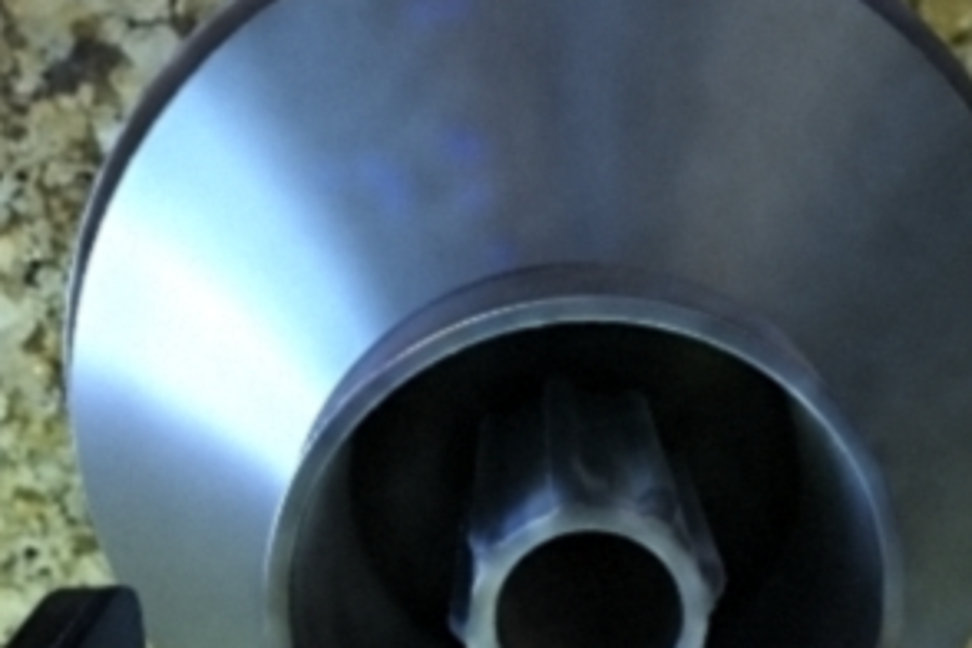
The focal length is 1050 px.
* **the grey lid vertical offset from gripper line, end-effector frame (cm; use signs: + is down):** -3
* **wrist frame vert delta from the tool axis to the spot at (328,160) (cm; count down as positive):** -4
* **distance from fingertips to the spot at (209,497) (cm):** 4
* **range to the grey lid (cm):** 10
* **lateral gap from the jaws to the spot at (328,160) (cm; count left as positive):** +3
